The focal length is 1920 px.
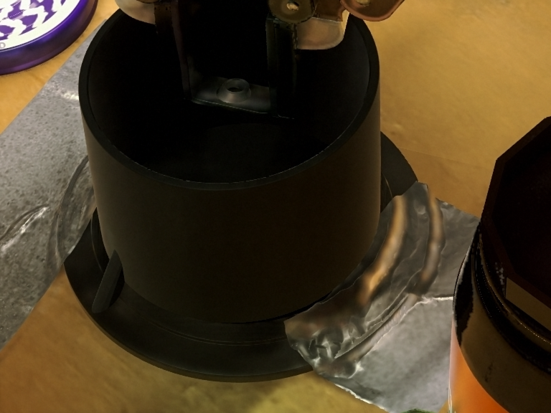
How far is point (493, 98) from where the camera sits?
1.922 ft

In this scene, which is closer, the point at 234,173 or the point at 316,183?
the point at 316,183

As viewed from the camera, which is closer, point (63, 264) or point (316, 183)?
point (316, 183)

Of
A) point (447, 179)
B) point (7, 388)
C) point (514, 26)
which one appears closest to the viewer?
point (7, 388)

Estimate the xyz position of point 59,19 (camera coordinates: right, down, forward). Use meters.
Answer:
(-0.068, -0.059, 0.604)

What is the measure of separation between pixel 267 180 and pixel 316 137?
0.304 feet

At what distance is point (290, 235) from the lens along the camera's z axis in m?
0.502

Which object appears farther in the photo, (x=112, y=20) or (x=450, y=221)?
(x=450, y=221)

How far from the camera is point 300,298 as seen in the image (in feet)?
1.724

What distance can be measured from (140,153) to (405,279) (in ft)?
0.292

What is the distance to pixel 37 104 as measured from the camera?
59.4 centimetres

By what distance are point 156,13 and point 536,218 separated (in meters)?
0.130

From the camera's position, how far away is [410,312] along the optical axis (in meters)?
0.537

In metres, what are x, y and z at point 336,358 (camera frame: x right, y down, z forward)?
(0.017, 0.042, 0.526)

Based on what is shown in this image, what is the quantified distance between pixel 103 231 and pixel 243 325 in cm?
4.8

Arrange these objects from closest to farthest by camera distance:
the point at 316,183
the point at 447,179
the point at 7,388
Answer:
the point at 316,183, the point at 7,388, the point at 447,179

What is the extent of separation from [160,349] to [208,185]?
0.067 m

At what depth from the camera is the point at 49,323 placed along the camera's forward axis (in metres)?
0.543

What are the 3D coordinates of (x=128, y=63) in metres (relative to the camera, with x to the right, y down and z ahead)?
(-0.041, -0.040, 0.537)

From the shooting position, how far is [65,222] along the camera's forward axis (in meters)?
0.560

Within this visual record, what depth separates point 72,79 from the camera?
0.600 m

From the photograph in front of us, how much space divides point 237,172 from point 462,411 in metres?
0.159

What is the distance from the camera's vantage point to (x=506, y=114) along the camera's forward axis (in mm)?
582
